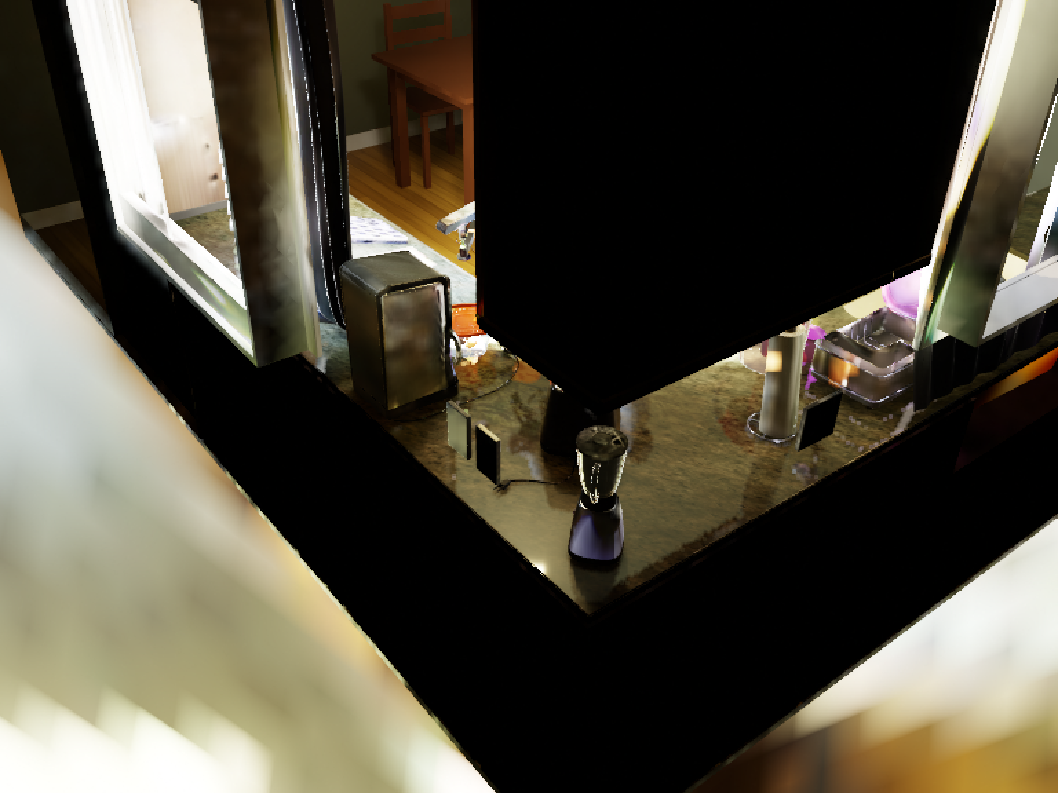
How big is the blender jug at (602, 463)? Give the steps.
Actual size ≈ 14.8 cm
Edge pixels: (602, 425), (602, 498)
Size in pixels = 498 - 425 = 73 px
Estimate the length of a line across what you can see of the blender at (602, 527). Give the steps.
Actual size ≈ 11.1 cm
Edge pixels: (572, 525), (623, 529)
Size in pixels = sqrt((623 - 572)^2 + (529 - 525)^2) = 51 px
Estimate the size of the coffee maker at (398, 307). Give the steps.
Actual size ≈ 40.2 cm
Edge pixels: (391, 252), (413, 410)
Size in pixels = sqrt((413 - 391)^2 + (410 - 252)^2) = 160 px
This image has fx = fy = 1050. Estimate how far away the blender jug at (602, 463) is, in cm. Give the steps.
Distance = focal length * actual size / size in pixels = 1050 * 14.8 / 73 = 212.9 cm
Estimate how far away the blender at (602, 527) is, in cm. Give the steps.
Distance = focal length * actual size / size in pixels = 1050 * 11.1 / 51 = 228.5 cm
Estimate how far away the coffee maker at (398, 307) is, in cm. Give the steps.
Distance = focal length * actual size / size in pixels = 1050 * 40.2 / 160 = 263.8 cm
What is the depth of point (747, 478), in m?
2.477
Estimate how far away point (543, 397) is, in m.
2.742
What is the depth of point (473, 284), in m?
3.241
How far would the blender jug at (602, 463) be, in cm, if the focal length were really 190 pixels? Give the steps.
Distance = focal length * actual size / size in pixels = 190 * 14.8 / 73 = 38.5 cm
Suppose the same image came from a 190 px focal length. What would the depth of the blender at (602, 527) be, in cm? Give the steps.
Distance = focal length * actual size / size in pixels = 190 * 11.1 / 51 = 41.4 cm
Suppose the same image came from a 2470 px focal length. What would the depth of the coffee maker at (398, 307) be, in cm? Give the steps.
Distance = focal length * actual size / size in pixels = 2470 * 40.2 / 160 = 620.6 cm
